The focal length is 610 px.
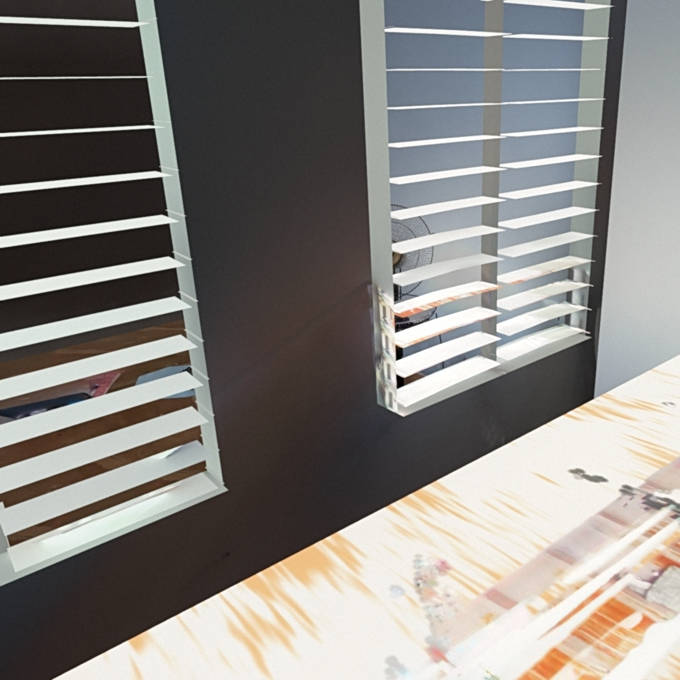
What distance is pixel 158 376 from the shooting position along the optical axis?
2.059 metres

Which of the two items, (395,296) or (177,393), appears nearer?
(177,393)

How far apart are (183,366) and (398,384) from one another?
1.188m

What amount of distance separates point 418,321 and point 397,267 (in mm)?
593

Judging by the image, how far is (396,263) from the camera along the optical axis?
9.049 ft

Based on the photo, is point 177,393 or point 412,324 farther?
point 412,324

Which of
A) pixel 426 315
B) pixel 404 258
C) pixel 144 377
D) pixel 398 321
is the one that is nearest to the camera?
pixel 144 377

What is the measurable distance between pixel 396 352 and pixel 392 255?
46.7cm

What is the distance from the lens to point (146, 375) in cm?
207.5

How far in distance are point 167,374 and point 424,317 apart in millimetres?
956

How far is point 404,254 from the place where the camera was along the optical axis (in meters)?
2.743

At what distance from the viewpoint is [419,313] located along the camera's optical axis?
7.725 feet

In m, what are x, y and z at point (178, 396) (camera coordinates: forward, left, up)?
(1.935, 0.510, -0.177)

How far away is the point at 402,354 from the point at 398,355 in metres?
0.022

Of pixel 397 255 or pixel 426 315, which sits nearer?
pixel 426 315

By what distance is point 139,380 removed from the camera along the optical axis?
2.043 m

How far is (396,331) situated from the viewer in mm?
2244

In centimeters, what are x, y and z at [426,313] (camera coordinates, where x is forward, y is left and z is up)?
(235.5, -33.3, 10.3)

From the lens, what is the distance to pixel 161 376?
6.746 feet

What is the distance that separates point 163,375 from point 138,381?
8.2 centimetres

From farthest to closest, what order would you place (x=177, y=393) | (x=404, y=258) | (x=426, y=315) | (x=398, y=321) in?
(x=404, y=258) → (x=398, y=321) → (x=426, y=315) → (x=177, y=393)

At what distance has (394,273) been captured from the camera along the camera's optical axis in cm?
280.2

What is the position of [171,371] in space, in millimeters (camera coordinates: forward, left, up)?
(2102, 576, -106)
